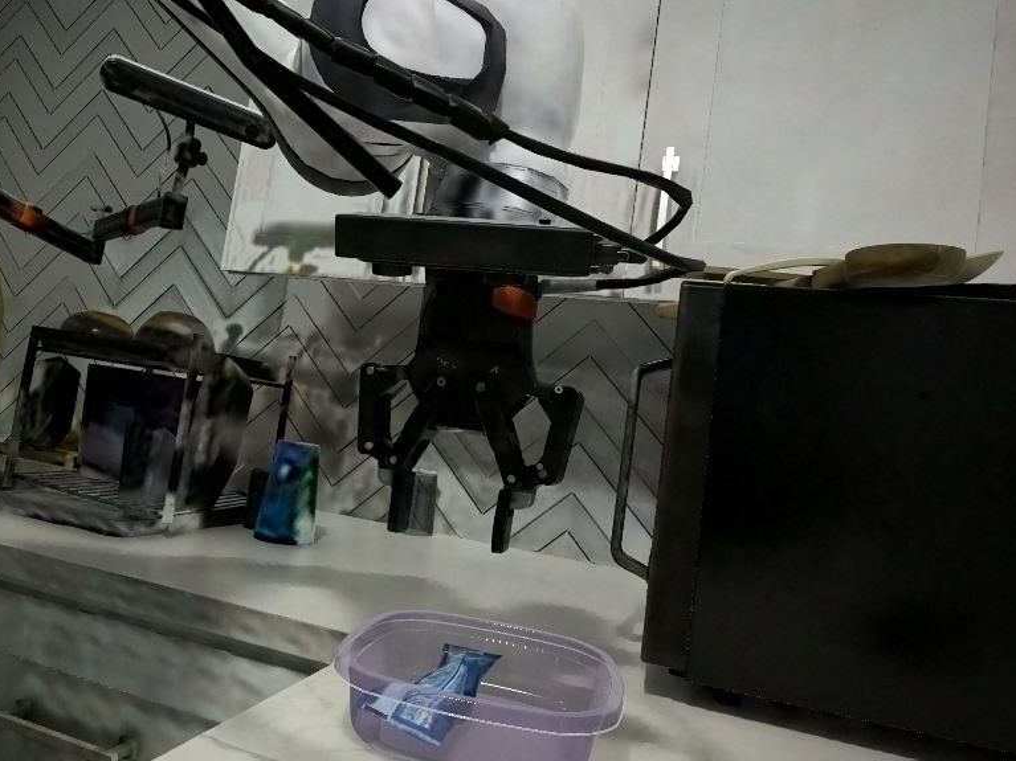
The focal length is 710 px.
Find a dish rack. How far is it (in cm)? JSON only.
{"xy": [154, 500], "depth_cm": 93.1}
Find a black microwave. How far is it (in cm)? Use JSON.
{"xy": [881, 544], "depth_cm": 50.1}
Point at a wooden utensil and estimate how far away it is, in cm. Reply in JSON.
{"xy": [851, 270], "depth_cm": 50.9}
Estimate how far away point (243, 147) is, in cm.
108.5
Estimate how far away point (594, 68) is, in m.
0.929
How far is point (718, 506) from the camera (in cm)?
53.6
